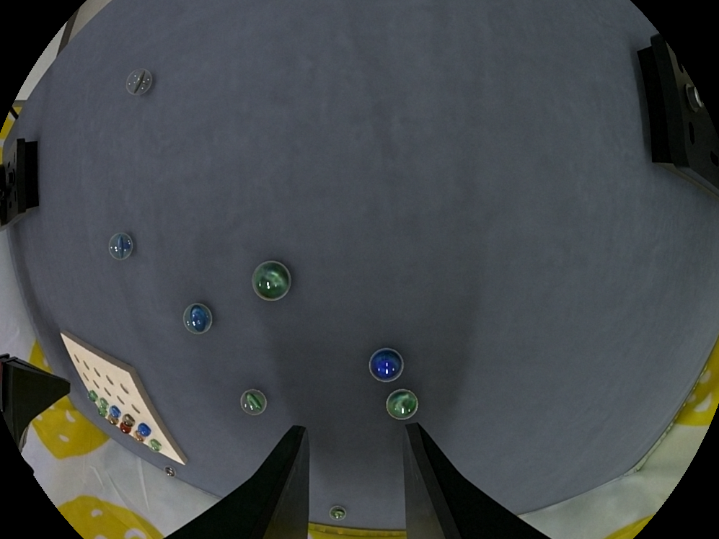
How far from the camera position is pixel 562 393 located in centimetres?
10.8

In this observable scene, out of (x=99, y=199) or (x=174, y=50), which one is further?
(x=99, y=199)

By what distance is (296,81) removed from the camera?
2.99 inches

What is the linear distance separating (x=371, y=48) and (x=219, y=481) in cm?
35.0

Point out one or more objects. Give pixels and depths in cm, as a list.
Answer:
- royal blue marble (385, 368): 9.4 cm
- green marble (398, 401): 10.2 cm
- light wood board (117, 390): 14.4 cm

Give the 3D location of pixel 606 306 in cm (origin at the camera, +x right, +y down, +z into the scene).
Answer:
(12.2, 1.8, 9.0)

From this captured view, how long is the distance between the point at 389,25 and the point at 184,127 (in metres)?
0.090

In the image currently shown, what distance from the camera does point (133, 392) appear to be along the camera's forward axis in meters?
0.137

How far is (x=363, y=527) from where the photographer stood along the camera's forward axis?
187 mm

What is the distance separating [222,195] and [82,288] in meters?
0.165

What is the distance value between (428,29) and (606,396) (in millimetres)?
227

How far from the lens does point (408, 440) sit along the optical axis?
65 millimetres

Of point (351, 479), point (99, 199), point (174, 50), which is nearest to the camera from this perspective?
point (174, 50)

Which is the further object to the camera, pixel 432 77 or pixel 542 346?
pixel 542 346

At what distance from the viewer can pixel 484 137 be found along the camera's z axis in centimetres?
7.7

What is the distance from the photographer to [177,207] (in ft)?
0.311

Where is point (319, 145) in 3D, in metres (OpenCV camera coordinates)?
(-0.014, -0.043, 0.083)

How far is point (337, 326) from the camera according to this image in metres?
0.105
